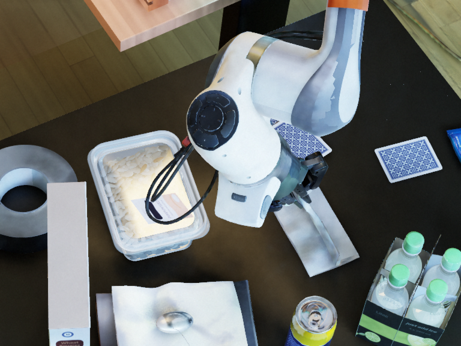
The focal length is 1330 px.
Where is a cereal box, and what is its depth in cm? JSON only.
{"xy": [63, 238], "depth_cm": 156.5}
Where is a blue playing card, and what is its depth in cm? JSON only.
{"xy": [415, 164], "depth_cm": 200.9}
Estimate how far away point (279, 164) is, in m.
1.679
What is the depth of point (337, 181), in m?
1.983
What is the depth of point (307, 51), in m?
1.609
